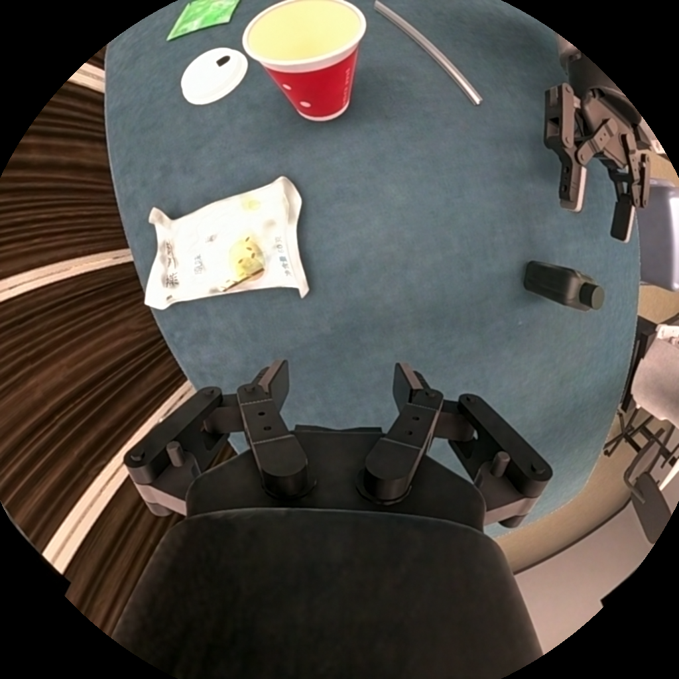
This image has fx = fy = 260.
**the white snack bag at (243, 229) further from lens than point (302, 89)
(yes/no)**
Yes.

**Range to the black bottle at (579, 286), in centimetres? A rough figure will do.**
15 centimetres.

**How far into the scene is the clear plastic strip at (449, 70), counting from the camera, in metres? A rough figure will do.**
0.14 metres.

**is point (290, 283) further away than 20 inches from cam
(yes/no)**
No.

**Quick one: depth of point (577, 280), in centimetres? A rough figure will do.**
15 centimetres.

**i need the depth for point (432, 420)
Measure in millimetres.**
80 millimetres.

